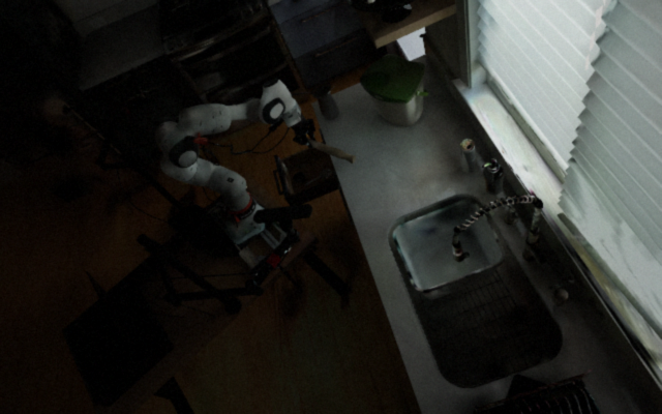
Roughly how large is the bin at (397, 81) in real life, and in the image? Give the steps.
Real size ≈ 28.6 cm
Opposite edges: (361, 77), (422, 98)
Size in pixels = √((422 − 361)² + (98 − 77)²) = 65 px
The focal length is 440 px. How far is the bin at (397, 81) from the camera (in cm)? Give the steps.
Distance = focal length × real size ÷ size in pixels = 440 × 28.6 ÷ 65 = 193.6 cm
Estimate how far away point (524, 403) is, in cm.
125.7
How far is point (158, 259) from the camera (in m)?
1.47
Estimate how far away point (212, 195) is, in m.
3.43
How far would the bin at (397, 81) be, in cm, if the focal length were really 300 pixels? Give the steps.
Distance = focal length × real size ÷ size in pixels = 300 × 28.6 ÷ 65 = 132.0 cm
